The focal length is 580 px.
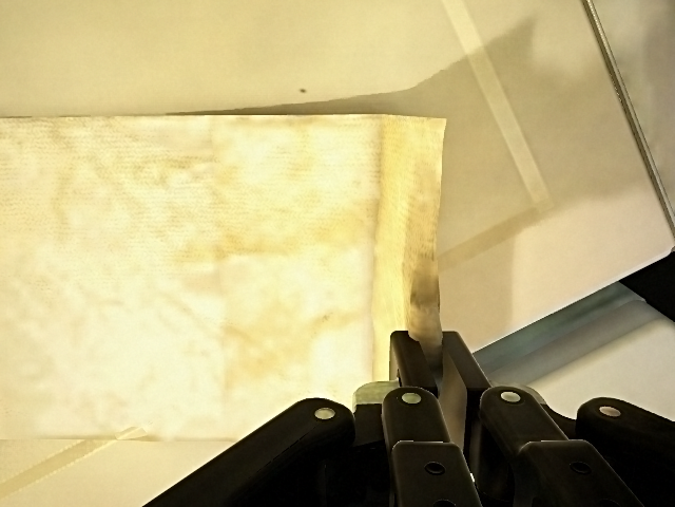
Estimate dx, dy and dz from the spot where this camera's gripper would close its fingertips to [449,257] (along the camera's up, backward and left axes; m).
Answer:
(0.029, -0.089, -0.026)

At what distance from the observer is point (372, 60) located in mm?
233

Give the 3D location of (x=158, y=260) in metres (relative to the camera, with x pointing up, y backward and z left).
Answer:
(-0.003, -0.252, 0.078)

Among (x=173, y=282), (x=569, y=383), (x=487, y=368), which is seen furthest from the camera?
(x=487, y=368)

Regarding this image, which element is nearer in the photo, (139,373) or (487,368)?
(139,373)

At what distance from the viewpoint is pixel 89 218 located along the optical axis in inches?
9.66

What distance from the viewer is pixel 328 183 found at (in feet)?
0.751

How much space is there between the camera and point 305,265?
24.0cm

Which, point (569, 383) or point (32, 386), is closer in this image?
point (32, 386)

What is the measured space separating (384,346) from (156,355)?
112 mm

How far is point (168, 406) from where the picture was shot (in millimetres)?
271

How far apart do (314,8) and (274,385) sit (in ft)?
0.521

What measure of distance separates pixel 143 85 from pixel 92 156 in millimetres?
37

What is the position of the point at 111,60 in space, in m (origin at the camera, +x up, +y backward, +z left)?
(0.076, -0.230, 0.090)

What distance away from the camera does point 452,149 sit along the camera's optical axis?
9.61 inches

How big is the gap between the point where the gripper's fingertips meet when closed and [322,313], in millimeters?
83

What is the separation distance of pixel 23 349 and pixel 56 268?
1.68 inches

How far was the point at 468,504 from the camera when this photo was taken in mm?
83

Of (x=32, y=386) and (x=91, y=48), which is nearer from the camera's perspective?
(x=91, y=48)

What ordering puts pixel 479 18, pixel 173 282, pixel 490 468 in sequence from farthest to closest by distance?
pixel 173 282 → pixel 479 18 → pixel 490 468

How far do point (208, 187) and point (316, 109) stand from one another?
5.5cm

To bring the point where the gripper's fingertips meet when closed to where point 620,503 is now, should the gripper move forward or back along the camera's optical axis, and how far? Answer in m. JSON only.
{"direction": "back", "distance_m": 0.083}

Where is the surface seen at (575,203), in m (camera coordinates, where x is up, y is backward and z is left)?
(0.022, -0.250, -0.102)

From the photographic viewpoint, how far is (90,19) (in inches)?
8.89

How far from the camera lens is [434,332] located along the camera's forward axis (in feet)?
0.508

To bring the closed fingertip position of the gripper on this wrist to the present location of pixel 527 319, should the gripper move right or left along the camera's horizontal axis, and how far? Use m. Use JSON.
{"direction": "right", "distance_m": 0.063}

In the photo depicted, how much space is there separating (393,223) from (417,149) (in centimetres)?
3.1
